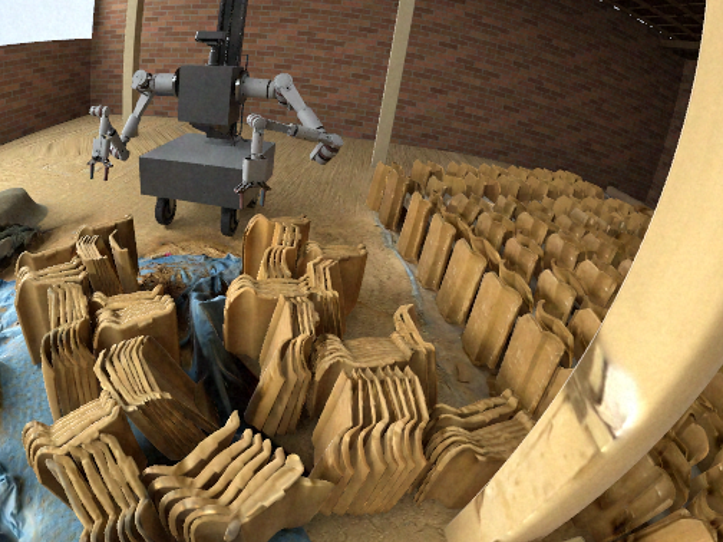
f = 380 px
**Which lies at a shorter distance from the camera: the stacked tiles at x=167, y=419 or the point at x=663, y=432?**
the point at x=663, y=432

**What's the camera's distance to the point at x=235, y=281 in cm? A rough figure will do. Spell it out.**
one hundred five centimetres

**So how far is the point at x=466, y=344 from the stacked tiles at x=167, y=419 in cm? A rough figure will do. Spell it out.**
one hundred five centimetres

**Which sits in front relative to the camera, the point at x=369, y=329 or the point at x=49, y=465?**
the point at x=49, y=465

